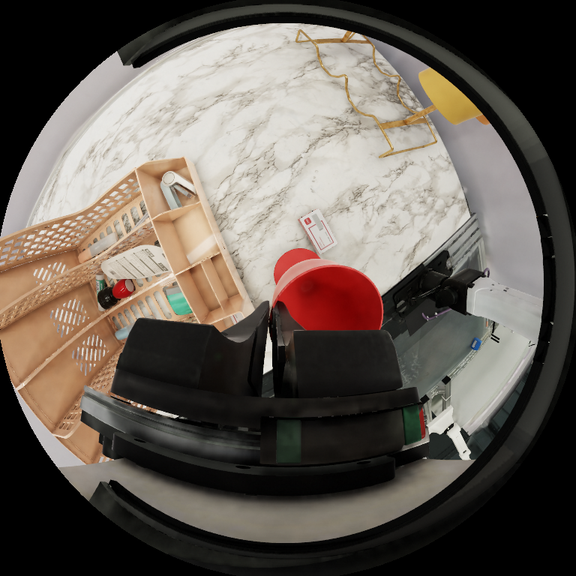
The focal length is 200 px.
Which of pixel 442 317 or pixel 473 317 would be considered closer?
pixel 442 317

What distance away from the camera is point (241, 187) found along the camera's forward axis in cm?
29.3

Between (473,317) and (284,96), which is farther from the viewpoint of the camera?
(473,317)

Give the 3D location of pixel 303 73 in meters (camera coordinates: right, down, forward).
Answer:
(0.030, -0.418, 0.230)

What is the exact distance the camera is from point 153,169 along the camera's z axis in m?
0.21

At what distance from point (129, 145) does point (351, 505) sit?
0.48m

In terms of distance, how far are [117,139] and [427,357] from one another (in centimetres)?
94.2

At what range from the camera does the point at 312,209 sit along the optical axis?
1.050ft

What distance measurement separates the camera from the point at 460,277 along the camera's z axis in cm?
26.6

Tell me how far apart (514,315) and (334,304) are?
283mm

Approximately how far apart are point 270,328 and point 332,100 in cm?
41.5

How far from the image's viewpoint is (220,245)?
284 mm

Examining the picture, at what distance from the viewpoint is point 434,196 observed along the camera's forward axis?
0.34 m

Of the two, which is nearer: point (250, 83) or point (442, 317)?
point (250, 83)

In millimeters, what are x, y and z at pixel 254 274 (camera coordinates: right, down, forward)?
(-57, -24, 338)

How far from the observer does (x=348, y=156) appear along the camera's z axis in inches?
11.73

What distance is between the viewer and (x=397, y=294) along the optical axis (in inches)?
15.18
